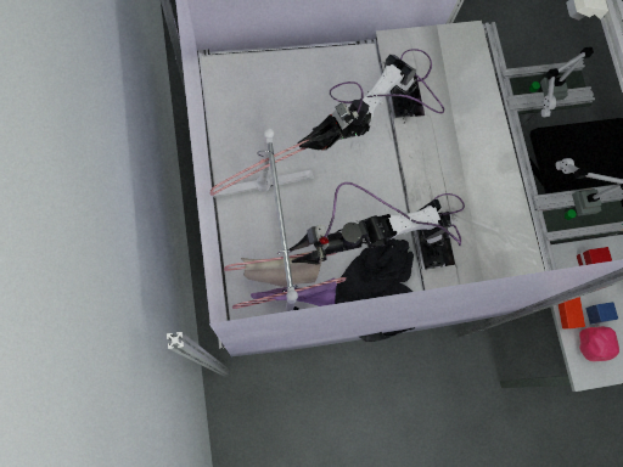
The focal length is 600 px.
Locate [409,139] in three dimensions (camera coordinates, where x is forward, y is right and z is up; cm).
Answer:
(237.3, 38.4, 37.0)

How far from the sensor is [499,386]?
2911 millimetres

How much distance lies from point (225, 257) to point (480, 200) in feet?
3.258

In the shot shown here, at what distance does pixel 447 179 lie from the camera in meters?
2.340

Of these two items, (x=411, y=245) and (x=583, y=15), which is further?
(x=411, y=245)

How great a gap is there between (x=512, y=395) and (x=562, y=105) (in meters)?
1.376

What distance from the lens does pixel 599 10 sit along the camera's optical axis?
4.630 ft

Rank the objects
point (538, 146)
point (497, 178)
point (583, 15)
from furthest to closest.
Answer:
point (538, 146)
point (497, 178)
point (583, 15)

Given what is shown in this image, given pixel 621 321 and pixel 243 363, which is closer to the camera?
pixel 621 321

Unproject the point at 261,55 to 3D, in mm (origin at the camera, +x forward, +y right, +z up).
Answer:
(2431, -203, 717)

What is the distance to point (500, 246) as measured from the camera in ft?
7.494

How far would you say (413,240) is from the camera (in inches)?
90.03

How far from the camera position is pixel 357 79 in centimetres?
243.4

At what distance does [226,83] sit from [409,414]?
1711mm

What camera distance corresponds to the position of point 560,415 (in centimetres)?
289.5

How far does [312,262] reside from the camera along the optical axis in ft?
5.781

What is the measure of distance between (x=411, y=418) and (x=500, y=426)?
42.6cm
